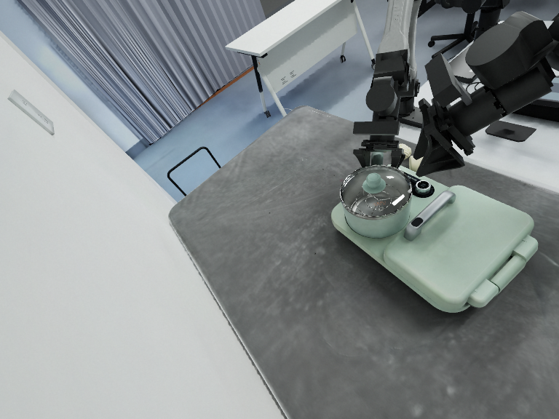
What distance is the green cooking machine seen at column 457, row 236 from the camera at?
I'd say 20.5 inches.
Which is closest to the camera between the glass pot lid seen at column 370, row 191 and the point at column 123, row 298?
The point at column 123, row 298 is the nearer one.
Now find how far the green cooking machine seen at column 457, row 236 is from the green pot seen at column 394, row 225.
About 4.7 inches apart.
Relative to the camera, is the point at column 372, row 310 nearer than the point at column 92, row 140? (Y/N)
Y
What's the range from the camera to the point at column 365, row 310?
22.7 inches from the camera.
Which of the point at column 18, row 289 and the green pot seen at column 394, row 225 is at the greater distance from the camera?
I'd go with the green pot seen at column 394, row 225.
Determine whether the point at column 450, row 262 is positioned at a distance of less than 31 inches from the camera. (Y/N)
Y
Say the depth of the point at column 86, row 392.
Approximately 7.9 inches.
